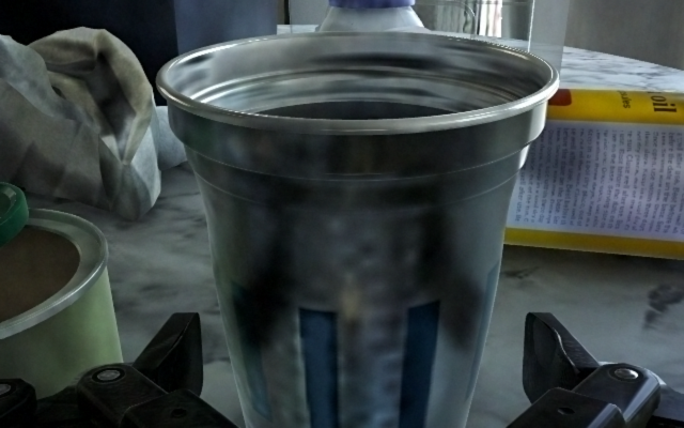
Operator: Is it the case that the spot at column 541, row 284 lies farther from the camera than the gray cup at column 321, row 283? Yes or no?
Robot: Yes
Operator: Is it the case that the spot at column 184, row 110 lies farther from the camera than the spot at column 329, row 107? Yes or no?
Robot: No
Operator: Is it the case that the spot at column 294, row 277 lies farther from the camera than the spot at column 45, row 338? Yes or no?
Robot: No
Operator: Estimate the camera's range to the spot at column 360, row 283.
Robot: ~136 mm
